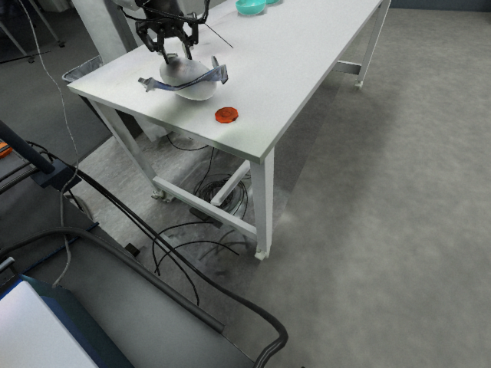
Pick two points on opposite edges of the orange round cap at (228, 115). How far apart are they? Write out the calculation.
Actual size ≈ 6.4 cm
Opposite edges: (214, 115), (238, 115)
Size in pixels = 238 − 214 = 24 px
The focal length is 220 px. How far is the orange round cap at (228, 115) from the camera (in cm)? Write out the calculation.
Distance from the camera = focal length × actual size ÷ size in pixels = 220 × 6.4 ÷ 24 = 58.7 cm
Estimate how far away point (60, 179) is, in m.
0.50
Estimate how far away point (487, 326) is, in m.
0.86
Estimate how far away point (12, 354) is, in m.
0.18
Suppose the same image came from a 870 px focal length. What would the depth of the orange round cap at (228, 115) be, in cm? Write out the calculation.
Distance from the camera = focal length × actual size ÷ size in pixels = 870 × 6.4 ÷ 24 = 232.0 cm
